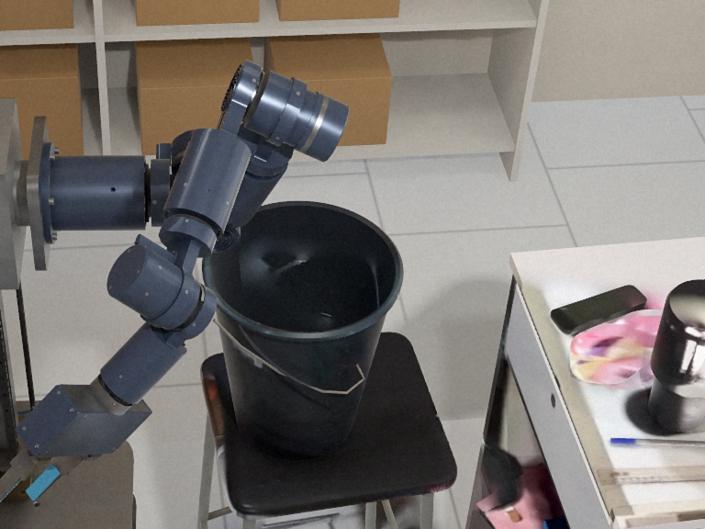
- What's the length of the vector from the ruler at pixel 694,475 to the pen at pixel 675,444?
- ~0.05 m
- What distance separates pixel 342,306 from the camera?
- ~2.38 m
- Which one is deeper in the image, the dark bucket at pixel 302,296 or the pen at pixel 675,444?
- The dark bucket
